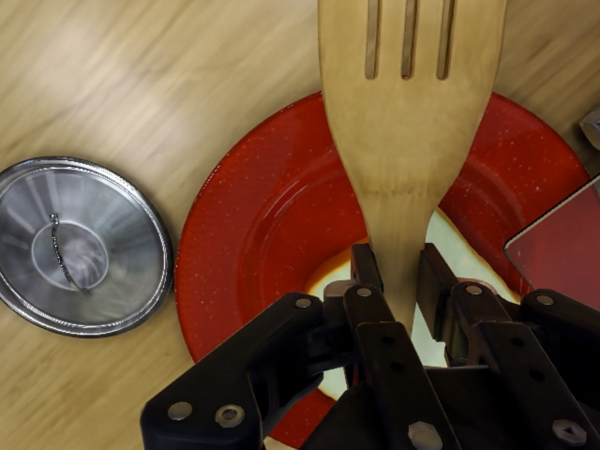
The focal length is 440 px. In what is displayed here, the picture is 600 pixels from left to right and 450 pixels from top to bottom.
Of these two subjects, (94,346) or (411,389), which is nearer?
(411,389)

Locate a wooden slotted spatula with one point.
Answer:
[385,137]

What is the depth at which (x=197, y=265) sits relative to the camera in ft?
0.842

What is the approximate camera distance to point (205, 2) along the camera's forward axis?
0.228 meters

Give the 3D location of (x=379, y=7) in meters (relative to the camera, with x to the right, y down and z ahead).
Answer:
(0.025, -0.068, 0.137)

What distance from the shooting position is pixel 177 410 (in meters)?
0.086

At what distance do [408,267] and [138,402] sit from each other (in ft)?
0.813

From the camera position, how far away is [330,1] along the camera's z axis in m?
0.137

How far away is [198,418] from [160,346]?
0.769ft

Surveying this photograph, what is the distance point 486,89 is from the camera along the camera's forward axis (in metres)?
0.144

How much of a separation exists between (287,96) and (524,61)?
0.429 ft

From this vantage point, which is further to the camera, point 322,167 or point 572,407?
point 322,167

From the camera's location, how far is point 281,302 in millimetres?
125

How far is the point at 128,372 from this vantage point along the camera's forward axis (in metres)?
0.310

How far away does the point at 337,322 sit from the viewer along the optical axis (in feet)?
0.407

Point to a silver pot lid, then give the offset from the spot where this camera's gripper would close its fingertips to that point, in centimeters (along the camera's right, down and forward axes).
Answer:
(68, 255), offset (-18.2, 0.4, 10.2)

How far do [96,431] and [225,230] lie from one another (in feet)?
0.661

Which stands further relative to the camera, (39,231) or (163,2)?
(39,231)

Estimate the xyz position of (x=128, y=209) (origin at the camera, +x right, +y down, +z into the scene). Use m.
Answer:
(-0.103, -0.009, 0.264)
